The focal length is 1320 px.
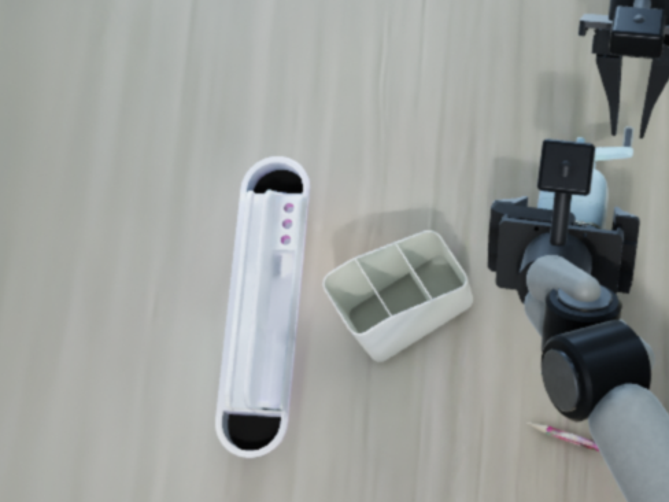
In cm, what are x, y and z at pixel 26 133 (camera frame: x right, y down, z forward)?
(-32.1, -12.2, 137.9)

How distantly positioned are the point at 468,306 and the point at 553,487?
182 millimetres

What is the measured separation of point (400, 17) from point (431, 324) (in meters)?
0.330

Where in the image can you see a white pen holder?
[390, 281]

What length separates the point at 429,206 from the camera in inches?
50.19

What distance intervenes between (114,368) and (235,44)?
0.354 metres

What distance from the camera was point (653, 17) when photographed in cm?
105.8

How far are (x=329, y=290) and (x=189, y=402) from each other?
0.649 feet

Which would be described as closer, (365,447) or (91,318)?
(365,447)

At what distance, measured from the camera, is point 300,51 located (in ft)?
4.422

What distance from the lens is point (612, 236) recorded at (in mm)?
1078

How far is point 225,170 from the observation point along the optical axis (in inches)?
52.19

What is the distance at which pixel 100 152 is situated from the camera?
1357 millimetres

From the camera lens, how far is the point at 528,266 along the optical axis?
106.0 centimetres

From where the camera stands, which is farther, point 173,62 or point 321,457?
point 173,62

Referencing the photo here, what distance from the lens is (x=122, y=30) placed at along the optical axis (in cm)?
139.3

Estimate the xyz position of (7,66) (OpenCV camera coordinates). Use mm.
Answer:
(-348, -196, 1407)

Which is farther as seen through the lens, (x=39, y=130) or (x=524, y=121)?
(x=39, y=130)
